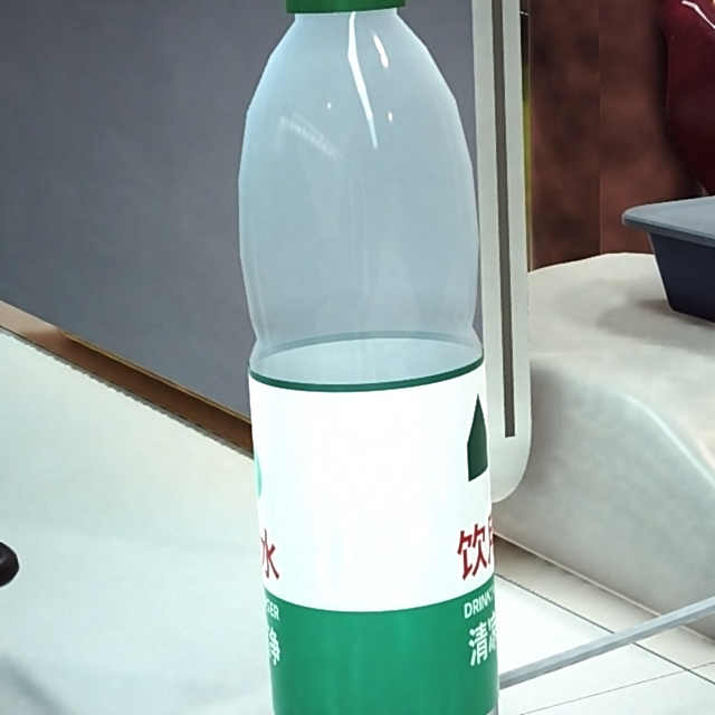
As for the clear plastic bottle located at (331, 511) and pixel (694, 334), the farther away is pixel (694, 334).
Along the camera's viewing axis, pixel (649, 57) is 98.2 centimetres out.
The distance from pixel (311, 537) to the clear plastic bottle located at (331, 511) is 0.9 centimetres.
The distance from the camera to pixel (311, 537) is 48.9 centimetres.
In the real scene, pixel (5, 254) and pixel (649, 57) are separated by 37.7 centimetres, point to point.
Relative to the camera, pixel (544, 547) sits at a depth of 72.6 centimetres.
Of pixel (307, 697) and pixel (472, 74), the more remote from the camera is pixel (472, 74).
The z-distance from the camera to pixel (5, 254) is 113.6 centimetres.
